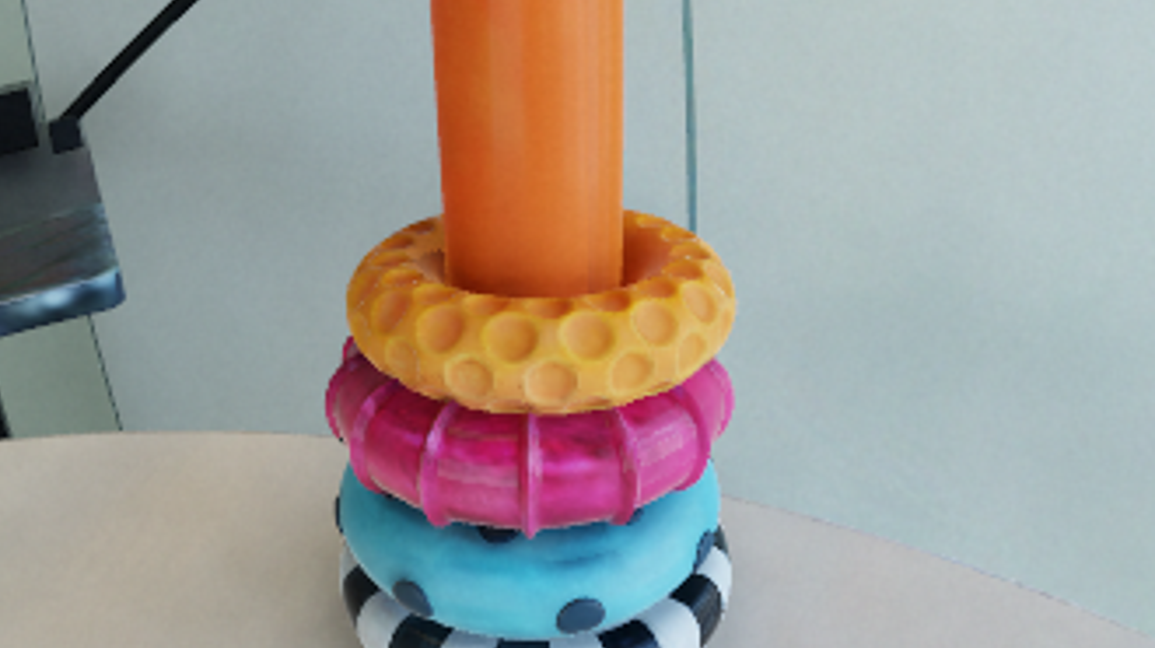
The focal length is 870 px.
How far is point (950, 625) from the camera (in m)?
0.203
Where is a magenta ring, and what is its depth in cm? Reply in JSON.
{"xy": [554, 457], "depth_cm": 16.4}
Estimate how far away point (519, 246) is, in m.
0.171
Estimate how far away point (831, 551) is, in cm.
24.0
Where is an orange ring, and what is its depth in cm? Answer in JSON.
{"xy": [568, 338], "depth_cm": 15.8}
